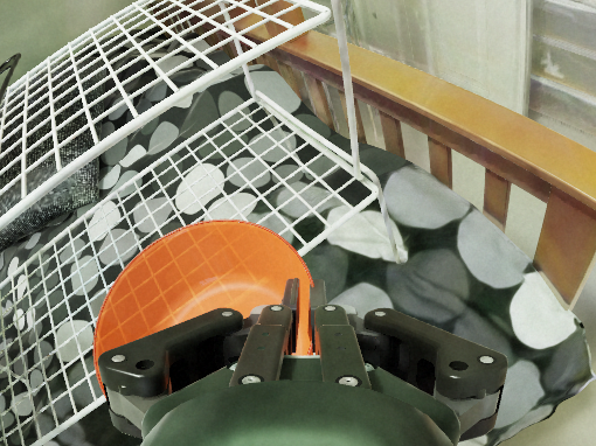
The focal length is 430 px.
> Tell me how far into the scene the spot at column 450, row 325 sits, measured from the camera. I need it in centimetres. Roughly is fine. Don't use digits.
Forty-nine centimetres
> Where along the depth axis is the spot at column 98, row 389, counting from the camera, in centimetres? Roughly is fine. Don't use digits.
Fifty-three centimetres
> Estimate how far from the lens the spot at column 593, row 329 is. I need it in centimetres. Roughly is fine. Don't use digits.
One hundred six centimetres
> I need to know: is the wire shelf at column 235, row 62 nearer the camera than the white wire rack at column 302, row 127 is?
Yes
> How much larger is the depth of the spot at column 572, row 193 than that of the spot at column 334, row 368, in centimetres? Roughly is fine. Don't use digits.
Twenty-four centimetres
> I'm trying to figure out if the spot at column 299, row 377 or the spot at column 264, row 431 is closer to the camera. Which?
The spot at column 264, row 431
